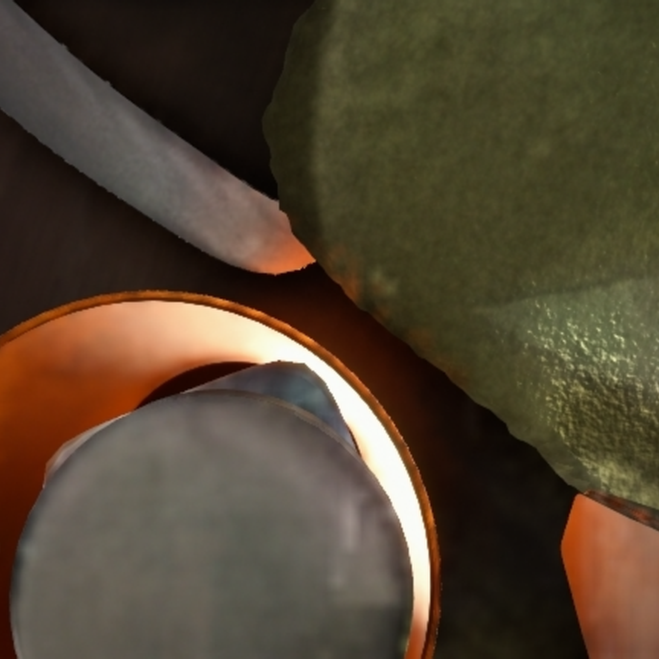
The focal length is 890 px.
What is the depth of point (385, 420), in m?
0.12
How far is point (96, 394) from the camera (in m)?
0.17
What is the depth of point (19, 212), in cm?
20.7
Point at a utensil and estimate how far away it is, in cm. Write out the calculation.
Pixel: (8, 58)
Opposite edges: (71, 165), (125, 94)
Size in the image = √((125 - 71)² + (165 - 94)²) = 89 px
Physical size ≈ 2.0 cm
Depth = focal length · physical size / size in the image = 890 · 2.0 / 89 = 20.0 cm
